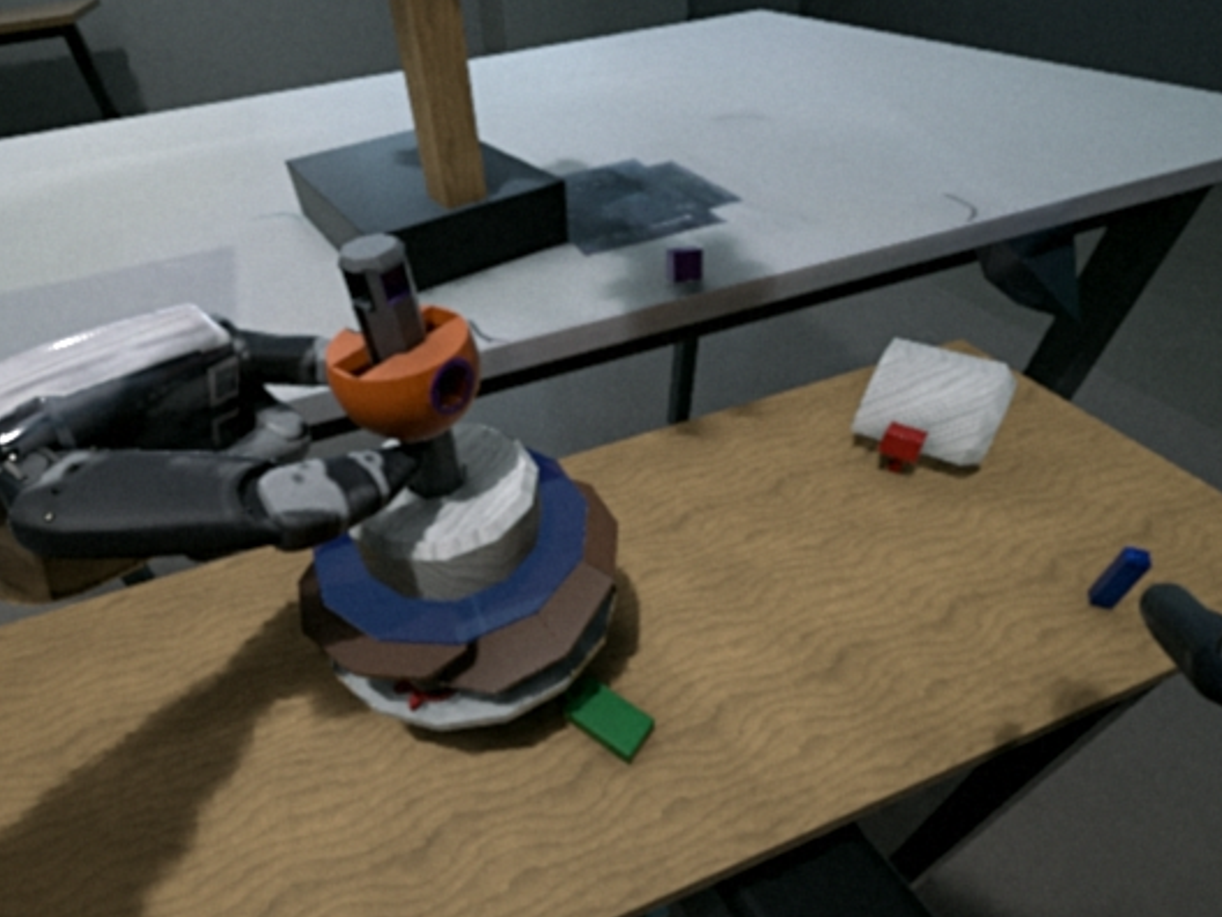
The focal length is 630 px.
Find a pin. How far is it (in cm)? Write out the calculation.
Location: (1128, 570)
Opposite edges: (1092, 606), (1145, 550)
Apparent span = √((1145 − 1092)² + (606 − 550)²) = 77 px
Real span ≈ 3.5 cm
Distance = focal length × real span / apparent span = 630 × 3.5 / 77 = 28.6 cm
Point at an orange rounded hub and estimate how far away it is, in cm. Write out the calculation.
Location: (403, 394)
Opposite edges: (335, 397), (478, 358)
Apparent span = √((478 − 335)² + (397 − 358)²) = 148 px
Real span ≈ 4.4 cm
Distance = focal length × real span / apparent span = 630 × 4.4 / 148 = 18.7 cm
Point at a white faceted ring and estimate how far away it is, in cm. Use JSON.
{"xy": [457, 556], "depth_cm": 21.1}
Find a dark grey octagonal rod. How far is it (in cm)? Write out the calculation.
Location: (385, 304)
Opposite edges: (351, 307), (413, 287)
Apparent span = √((413 − 351)² + (307 − 287)²) = 65 px
Real span ≈ 1.9 cm
Distance = focal length × real span / apparent span = 630 × 1.9 / 65 = 18.4 cm
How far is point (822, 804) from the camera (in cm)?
24.3
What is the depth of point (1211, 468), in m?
1.229
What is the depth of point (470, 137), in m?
0.349
